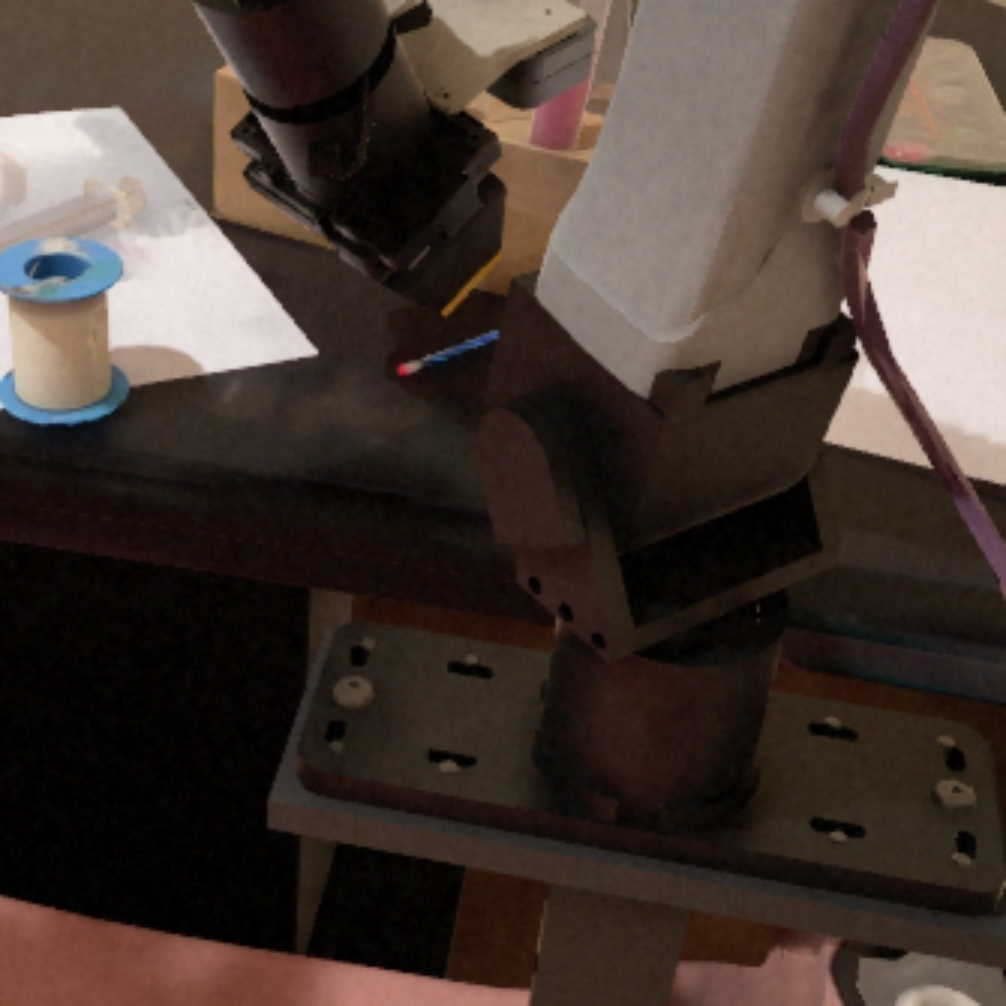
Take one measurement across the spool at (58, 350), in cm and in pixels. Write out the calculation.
Real size ~ 7.8 cm
Edge pixels: (52, 237), (62, 426)
Size in pixels = sqrt((62 - 52)**2 + (426 - 237)**2) = 189 px
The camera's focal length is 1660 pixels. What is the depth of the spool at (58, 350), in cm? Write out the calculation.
Distance = focal length * real size / size in pixels = 1660 * 7.8 / 189 = 68.5 cm
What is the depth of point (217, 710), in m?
1.125
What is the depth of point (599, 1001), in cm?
52.8
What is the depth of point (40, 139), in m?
0.910
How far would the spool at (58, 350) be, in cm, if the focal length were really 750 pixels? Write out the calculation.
Distance = focal length * real size / size in pixels = 750 * 7.8 / 189 = 31.0 cm
